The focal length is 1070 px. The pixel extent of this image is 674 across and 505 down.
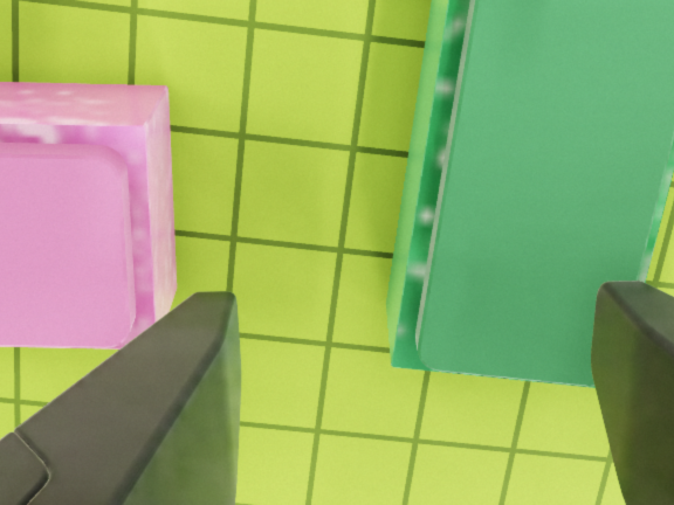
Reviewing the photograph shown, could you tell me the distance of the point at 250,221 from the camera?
6.27 inches

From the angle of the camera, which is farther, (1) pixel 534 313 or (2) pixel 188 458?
(1) pixel 534 313

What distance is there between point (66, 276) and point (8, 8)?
0.128 feet

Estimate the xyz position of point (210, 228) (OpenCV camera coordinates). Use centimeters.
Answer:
(-1.9, -0.4, 16.0)

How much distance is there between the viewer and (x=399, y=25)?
147 millimetres

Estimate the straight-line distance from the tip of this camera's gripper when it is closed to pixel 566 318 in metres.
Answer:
0.04

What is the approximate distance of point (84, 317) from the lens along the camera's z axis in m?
0.14

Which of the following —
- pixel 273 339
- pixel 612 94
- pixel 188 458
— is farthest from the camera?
pixel 273 339

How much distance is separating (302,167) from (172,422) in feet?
0.27

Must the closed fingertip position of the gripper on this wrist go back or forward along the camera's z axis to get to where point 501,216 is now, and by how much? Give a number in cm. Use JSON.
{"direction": "forward", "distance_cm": 2.3}

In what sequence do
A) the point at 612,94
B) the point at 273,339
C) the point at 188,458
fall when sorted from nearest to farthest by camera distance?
1. the point at 188,458
2. the point at 612,94
3. the point at 273,339

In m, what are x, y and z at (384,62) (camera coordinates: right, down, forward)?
(0.007, -0.026, 0.150)

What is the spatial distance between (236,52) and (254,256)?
0.102ft

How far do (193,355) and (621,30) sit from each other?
0.219 ft

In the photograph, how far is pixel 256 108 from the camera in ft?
0.50

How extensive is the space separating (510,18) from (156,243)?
55 mm

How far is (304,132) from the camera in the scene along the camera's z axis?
0.15m

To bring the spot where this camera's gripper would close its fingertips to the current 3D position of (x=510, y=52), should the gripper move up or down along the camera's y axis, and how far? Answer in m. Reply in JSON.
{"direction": "up", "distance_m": 0.032}

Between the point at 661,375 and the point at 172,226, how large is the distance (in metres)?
0.09

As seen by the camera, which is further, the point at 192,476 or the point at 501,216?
the point at 501,216

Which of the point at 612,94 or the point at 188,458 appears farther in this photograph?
the point at 612,94

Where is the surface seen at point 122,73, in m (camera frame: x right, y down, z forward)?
(-0.030, -0.025, 0.150)

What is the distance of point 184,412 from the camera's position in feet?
0.26

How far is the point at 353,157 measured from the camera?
155mm

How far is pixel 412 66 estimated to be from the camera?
0.15 meters

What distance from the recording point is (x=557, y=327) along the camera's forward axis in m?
0.14

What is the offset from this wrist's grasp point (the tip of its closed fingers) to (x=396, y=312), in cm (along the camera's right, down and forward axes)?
(0.0, 0.0, 3.8)
